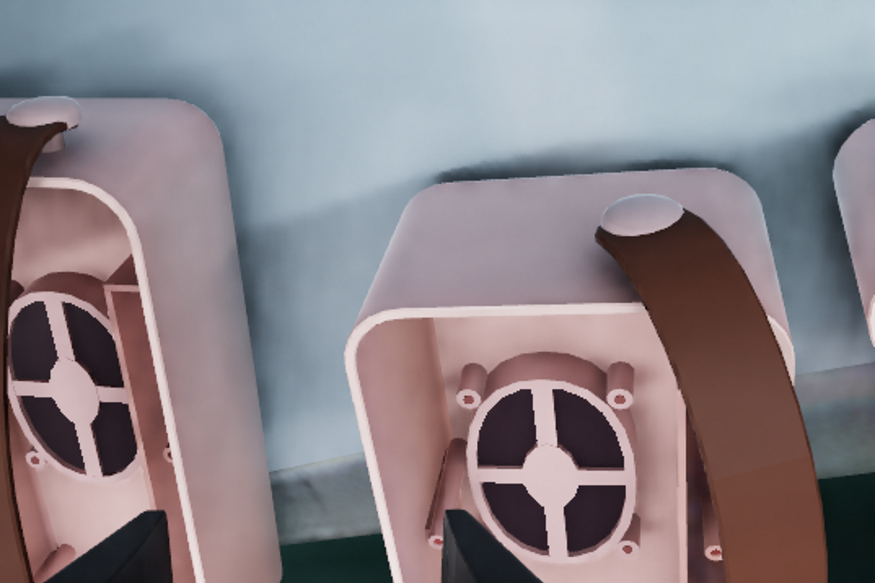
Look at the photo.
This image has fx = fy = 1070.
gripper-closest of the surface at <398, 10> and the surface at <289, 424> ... The surface at <398, 10>
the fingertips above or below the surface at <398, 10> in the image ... Below
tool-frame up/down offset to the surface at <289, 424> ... Down by 7.5 cm
